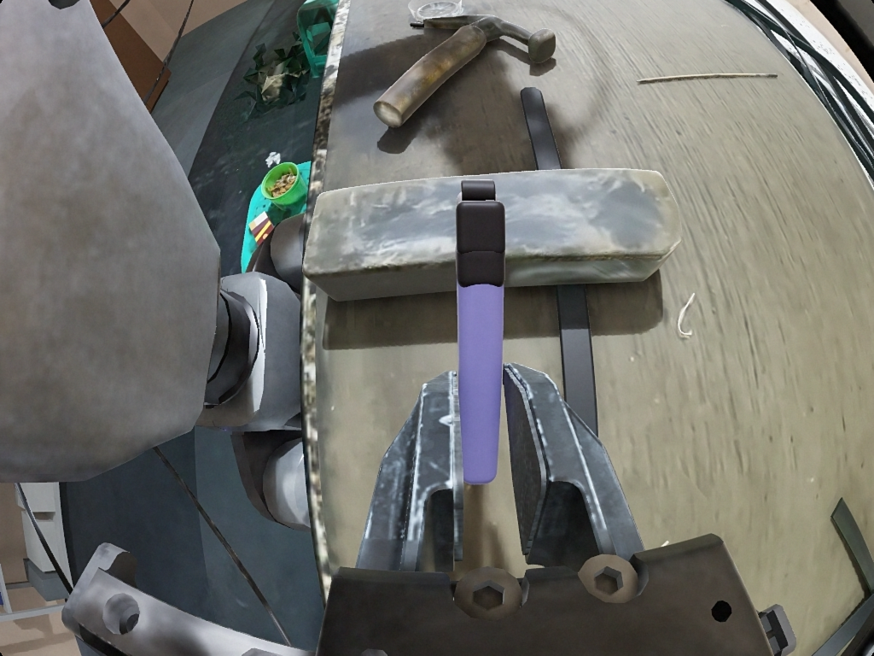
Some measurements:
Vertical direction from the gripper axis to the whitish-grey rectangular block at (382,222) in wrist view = up
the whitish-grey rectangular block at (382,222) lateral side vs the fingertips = left
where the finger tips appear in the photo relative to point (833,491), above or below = above
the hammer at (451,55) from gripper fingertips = 0.249 m
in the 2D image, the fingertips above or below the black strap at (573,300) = below
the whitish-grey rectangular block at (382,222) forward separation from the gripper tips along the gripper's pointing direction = 0.088 m
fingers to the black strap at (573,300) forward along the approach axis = 0.083 m
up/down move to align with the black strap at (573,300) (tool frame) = down: 0.011 m
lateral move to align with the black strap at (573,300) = right: 0.057 m
